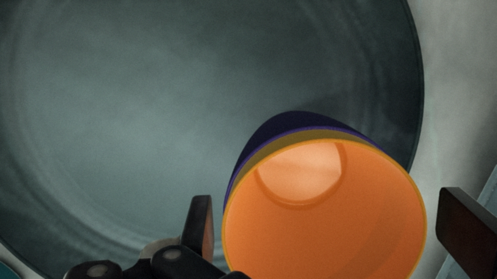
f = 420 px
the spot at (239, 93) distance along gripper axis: 3 inches
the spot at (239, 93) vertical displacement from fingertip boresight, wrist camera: 1 inch up
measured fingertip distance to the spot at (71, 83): 6 inches
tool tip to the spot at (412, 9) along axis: 4 inches
